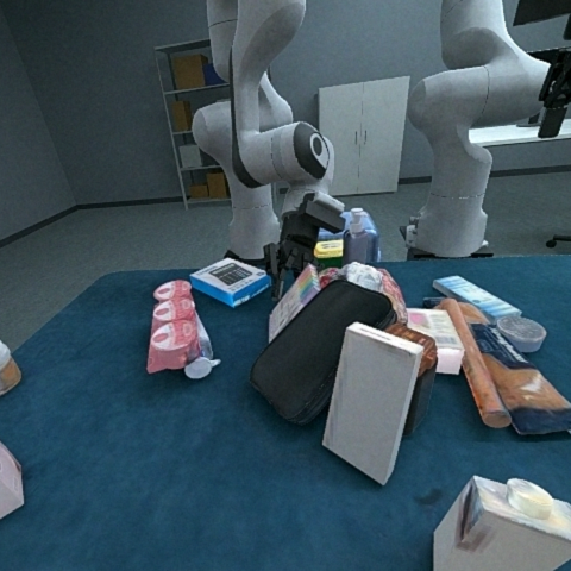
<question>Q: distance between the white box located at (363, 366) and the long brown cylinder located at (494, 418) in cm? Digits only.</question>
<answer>17.3</answer>
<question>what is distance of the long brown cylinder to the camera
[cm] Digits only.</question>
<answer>36.8</answer>
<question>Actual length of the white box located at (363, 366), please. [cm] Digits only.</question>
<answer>15.5</answer>
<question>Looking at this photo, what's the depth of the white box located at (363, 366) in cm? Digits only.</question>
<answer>34.8</answer>
